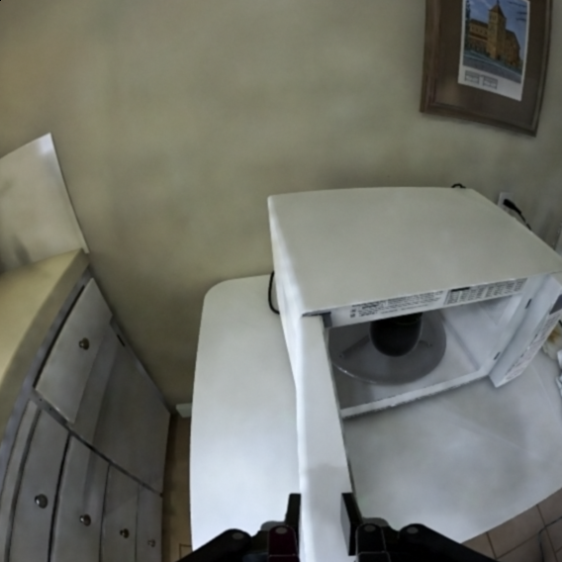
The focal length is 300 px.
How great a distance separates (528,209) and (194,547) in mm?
1408

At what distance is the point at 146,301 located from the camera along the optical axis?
3.026ft

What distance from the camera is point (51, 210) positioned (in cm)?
67.4

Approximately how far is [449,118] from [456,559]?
0.915 metres

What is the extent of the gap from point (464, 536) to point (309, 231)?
58.6 cm

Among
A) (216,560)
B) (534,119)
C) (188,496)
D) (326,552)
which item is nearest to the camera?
(216,560)

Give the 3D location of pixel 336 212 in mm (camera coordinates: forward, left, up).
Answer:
(525, -98, 124)

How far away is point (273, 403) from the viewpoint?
0.570 m

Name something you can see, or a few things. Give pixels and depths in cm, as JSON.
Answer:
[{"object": "white microwave", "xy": [513, 284], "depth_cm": 36.4}]

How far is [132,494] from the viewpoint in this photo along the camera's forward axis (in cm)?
74.0

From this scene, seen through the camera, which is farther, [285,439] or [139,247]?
[139,247]

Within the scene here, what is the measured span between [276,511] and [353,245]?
17.57 inches

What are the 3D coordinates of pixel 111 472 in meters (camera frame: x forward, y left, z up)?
(0.680, 0.529, -0.550)

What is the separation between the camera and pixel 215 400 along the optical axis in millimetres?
584

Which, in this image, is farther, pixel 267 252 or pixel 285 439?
pixel 267 252

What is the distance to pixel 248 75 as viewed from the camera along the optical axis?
58.3cm

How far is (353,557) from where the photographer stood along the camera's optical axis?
0.135 meters

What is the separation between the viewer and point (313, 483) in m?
0.184
